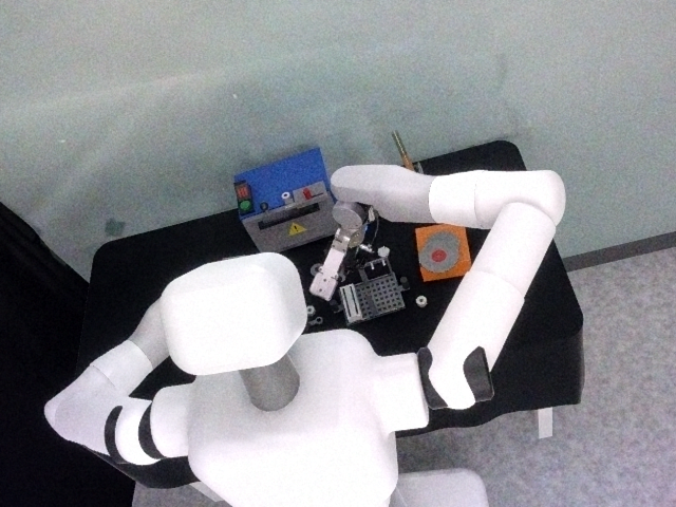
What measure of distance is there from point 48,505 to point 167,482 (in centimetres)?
36.5

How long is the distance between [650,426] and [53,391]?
1743mm

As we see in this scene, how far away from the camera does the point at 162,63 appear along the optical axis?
4.765 ft

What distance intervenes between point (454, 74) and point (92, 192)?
3.206 feet

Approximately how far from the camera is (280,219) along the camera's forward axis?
1568 mm

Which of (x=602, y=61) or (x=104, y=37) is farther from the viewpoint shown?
(x=602, y=61)

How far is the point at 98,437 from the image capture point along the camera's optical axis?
98.0cm

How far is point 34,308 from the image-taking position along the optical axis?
186.1cm

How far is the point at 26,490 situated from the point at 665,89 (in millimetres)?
1965

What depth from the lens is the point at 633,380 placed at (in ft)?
6.648

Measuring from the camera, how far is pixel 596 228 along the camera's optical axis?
2131 mm

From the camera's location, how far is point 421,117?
1.666 meters

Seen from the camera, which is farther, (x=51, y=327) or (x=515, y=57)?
(x=51, y=327)

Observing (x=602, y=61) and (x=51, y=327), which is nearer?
(x=602, y=61)

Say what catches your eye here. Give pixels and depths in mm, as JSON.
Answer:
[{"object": "grey holder", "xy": [354, 297], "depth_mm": 1540}, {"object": "orange block", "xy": [425, 233], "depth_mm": 1550}]

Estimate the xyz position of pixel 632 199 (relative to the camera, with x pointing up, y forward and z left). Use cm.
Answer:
(16.7, 203.0, -90.4)

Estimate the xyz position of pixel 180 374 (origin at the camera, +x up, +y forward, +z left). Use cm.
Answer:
(-28.7, 157.0, 37.5)

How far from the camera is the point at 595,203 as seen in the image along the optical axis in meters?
2.025
